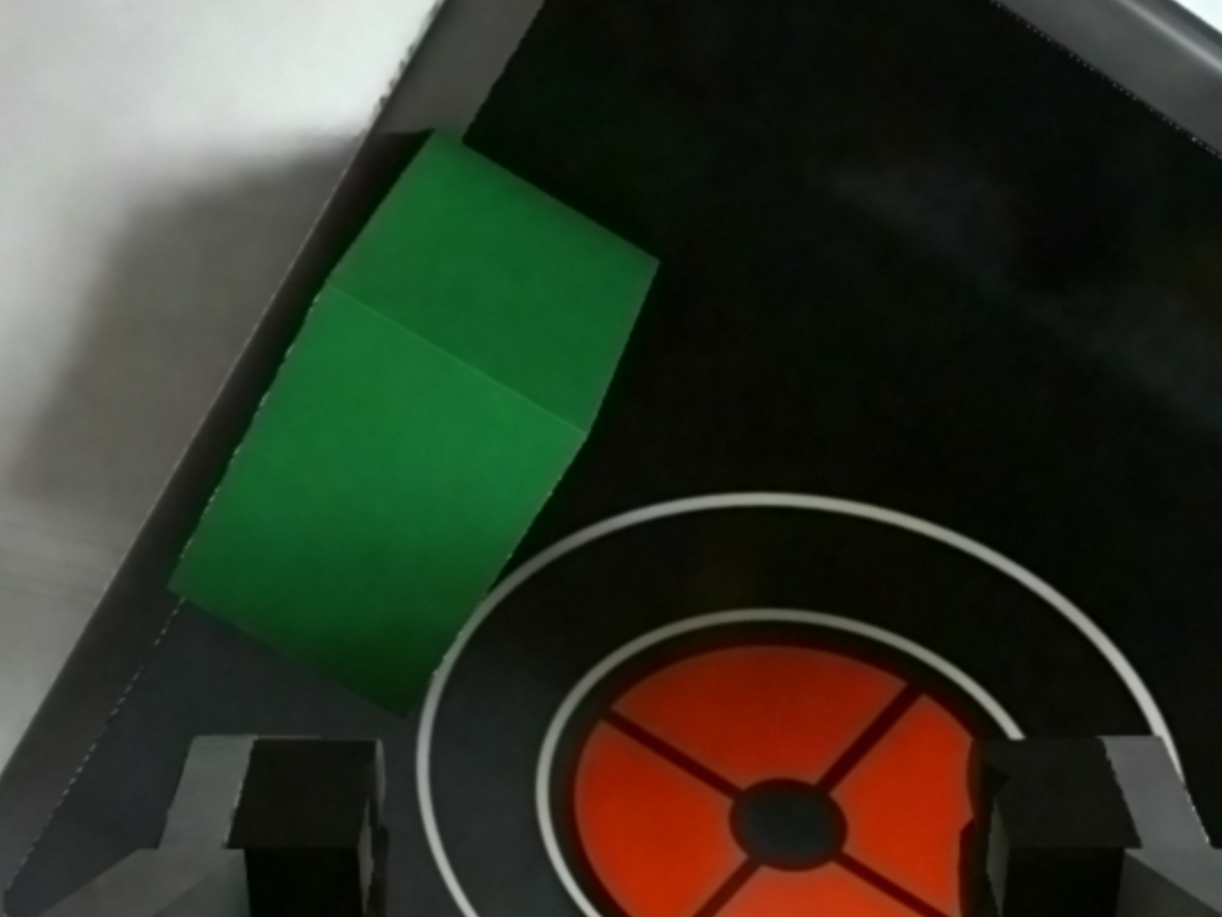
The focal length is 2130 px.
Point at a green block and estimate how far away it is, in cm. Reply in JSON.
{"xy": [417, 356], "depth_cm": 18.4}
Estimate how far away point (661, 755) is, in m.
0.25
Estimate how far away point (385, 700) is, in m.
0.20
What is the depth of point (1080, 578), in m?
0.23
